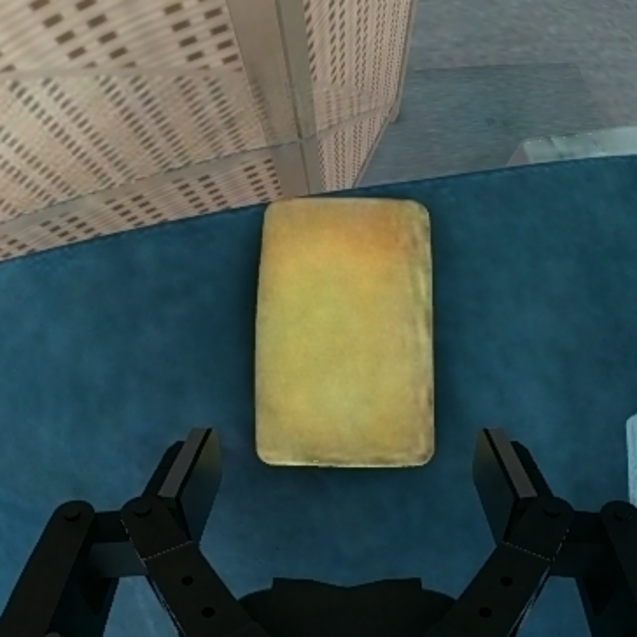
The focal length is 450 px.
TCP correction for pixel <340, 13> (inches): left by 0, up by 10
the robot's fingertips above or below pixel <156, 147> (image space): below
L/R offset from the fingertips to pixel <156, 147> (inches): left by 7
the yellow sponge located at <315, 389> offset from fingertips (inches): left by 0, up by 0, forward by 1
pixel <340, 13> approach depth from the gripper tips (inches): 13
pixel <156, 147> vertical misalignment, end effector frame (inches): up by 4
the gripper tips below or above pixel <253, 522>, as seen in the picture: above
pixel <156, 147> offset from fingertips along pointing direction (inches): 11
